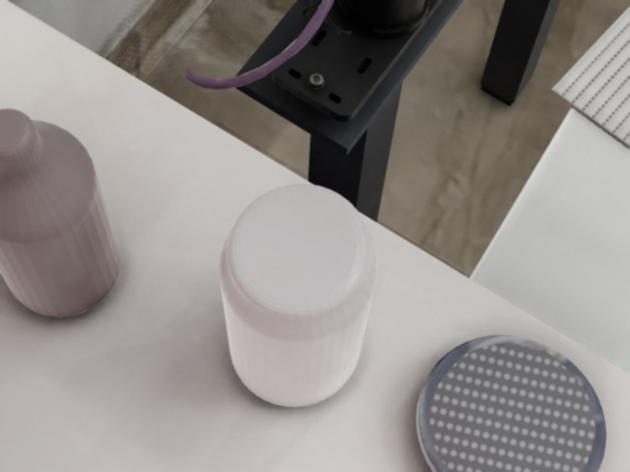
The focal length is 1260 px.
How far does the camera sit from point [351, 170], in feet? A rough figure will do.
Somewhere near 4 ft.

How far does the camera sit from the white round jar at [273, 352], in feet? A rough figure will do.
Somewhere near 2 ft.

How far does the camera sit from the brown bottle at [51, 218], in feet? A rough figure will do.
Somewhere near 2 ft.

How far does the camera sit from point [477, 6], in feet? A rough figure will do.
Somewhere near 6 ft.

